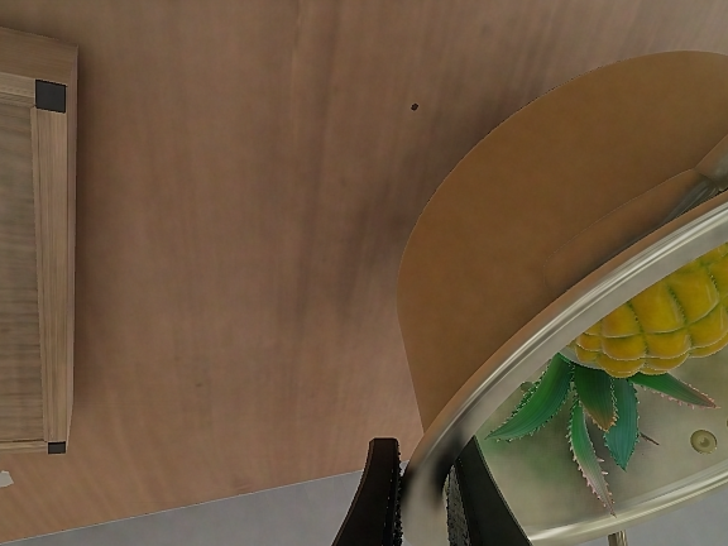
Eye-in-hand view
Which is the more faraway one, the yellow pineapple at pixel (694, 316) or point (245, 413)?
It would be point (245, 413).

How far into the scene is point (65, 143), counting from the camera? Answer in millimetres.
Roughly 142 mm from the viewpoint.

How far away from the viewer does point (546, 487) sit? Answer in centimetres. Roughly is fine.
Around 19 cm.

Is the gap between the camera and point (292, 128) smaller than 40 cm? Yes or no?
yes

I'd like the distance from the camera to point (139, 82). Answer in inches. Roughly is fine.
Close to 6 in.

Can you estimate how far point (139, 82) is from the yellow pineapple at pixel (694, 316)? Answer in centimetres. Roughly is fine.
Close to 16 cm.

